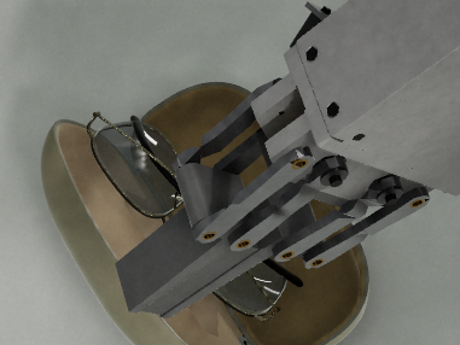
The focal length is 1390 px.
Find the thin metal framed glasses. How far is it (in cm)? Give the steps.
Pixel: (152, 196)
Endpoints: (107, 119), (176, 208)
Apparent size = sqrt((176 - 107)**2 + (208 - 119)**2) = 113 px
True size ~ 5.9 cm
Depth = focal length * true size / apparent size = 1390 * 5.9 / 113 = 72.6 cm
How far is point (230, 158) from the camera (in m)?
0.523
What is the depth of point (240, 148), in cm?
52.0
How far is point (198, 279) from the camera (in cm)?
55.1
